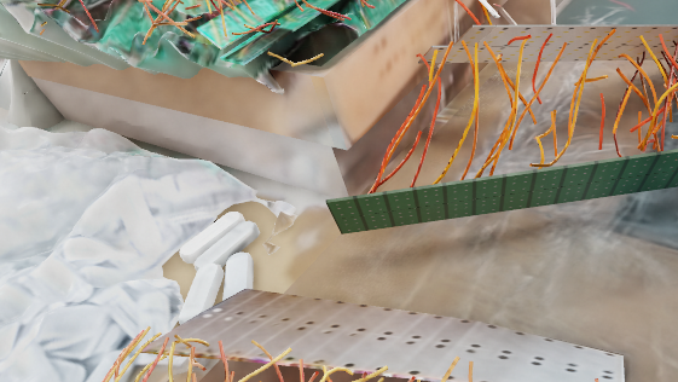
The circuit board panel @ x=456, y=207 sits 377 mm from the camera.
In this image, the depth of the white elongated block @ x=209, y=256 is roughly 456 mm.
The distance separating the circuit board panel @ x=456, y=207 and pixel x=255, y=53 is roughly 164 mm.
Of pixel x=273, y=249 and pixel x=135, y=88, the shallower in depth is pixel x=273, y=249.
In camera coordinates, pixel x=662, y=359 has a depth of 291 mm.
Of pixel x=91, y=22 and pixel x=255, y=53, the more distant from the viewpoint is pixel x=91, y=22.
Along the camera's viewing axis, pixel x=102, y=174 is 513 mm out.
